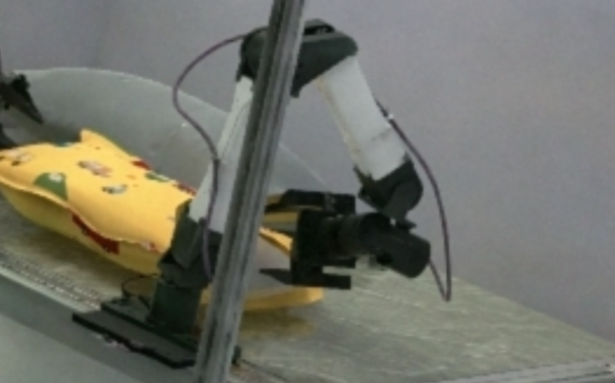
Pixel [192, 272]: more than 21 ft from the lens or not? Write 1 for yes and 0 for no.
0
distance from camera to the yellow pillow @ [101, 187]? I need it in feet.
approx. 14.5 ft
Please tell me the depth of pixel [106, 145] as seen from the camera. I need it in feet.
approx. 15.4 ft
